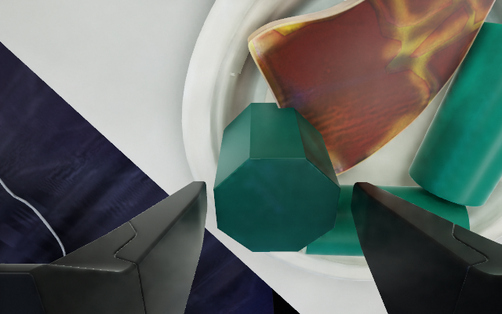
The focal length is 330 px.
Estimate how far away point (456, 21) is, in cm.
10.7
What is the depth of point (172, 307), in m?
0.077
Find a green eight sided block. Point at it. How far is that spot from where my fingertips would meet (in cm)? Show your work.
Where the fingertips would meet: at (279, 196), depth ≈ 11.0 cm
Green eight sided block: at (278, 165), depth ≈ 9.3 cm
Ahead = object depth - fingertip depth = 9.3 - 11.0 = -1.7 cm
Right of the fingertips ≈ -0.2 cm
Down from the fingertips ≈ -1.1 cm
Distance = √(ahead² + right² + down²) = √((-1.7)² + (-0.2)² + (-1.1)²) = 2.0 cm
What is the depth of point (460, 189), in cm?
11.9
